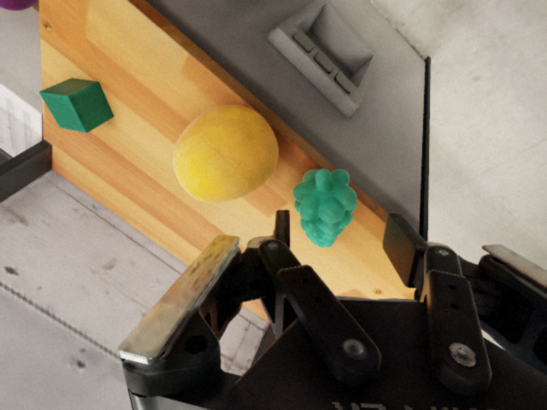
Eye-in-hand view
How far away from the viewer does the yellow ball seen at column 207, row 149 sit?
15.9 centimeters

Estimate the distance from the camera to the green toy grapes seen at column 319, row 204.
17.9 centimeters

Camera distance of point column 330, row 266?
27.6 centimeters

